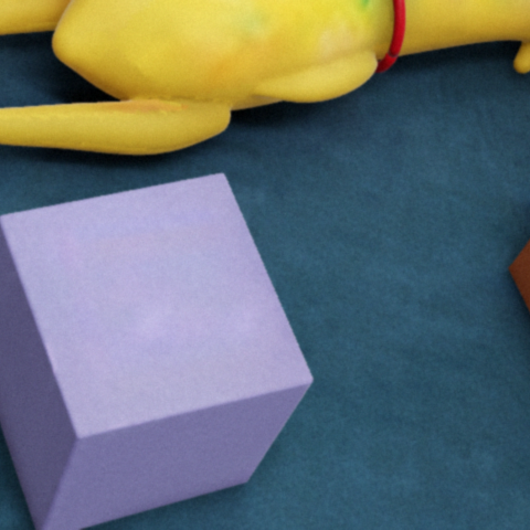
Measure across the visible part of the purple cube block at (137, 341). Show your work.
True size ≈ 9.8 cm
Edge pixels: (96, 197), (182, 500)
Size in pixels = √((182 − 96)² + (500 − 197)²) = 315 px
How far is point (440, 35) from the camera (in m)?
0.554
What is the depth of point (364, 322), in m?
0.510
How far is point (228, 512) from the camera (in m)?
0.459
